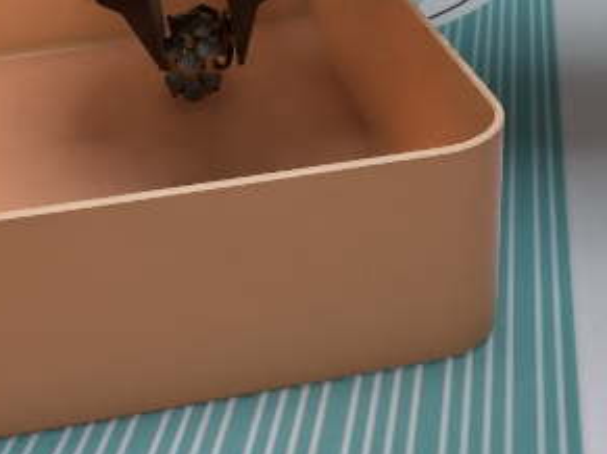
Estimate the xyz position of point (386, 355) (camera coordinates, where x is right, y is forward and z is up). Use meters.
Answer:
(0.016, 0.221, -0.024)

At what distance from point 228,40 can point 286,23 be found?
0.076 m

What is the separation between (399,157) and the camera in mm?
199

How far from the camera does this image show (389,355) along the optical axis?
0.221 meters

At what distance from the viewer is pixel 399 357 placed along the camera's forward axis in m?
0.222

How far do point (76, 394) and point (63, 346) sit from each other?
0.011 m

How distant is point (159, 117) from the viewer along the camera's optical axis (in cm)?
31.6

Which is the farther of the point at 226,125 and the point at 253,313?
the point at 226,125

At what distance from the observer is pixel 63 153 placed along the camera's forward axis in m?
0.301

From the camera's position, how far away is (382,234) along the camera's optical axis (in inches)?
8.10

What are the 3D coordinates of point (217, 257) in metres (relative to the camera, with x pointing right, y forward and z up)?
(-0.015, 0.200, -0.005)

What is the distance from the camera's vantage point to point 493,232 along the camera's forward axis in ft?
0.714

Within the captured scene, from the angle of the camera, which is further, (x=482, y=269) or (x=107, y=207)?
(x=482, y=269)

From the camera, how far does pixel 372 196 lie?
201mm

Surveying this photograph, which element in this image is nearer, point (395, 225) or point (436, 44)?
point (395, 225)

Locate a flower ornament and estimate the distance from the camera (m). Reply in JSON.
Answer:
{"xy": [209, 32], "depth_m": 0.288}

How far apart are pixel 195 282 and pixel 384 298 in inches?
1.42

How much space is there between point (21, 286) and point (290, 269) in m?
0.047
